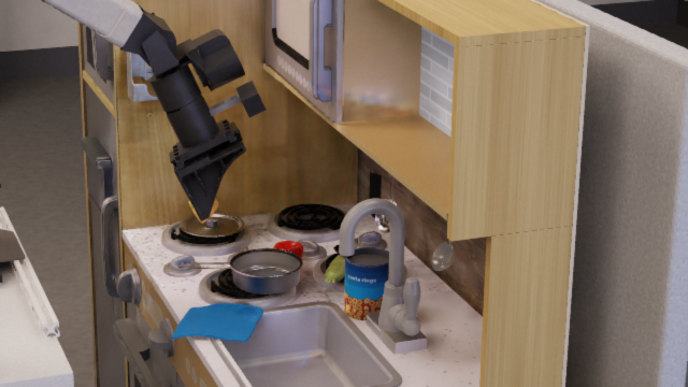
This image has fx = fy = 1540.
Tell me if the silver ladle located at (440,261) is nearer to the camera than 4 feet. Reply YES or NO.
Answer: NO
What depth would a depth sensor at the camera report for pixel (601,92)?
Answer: Its depth is about 6.1 feet.
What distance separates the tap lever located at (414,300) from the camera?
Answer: The camera is 6.3 feet from the tap lever located at (414,300).
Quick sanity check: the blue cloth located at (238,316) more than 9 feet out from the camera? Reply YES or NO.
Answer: NO
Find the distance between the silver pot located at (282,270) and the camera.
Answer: About 7.0 feet.
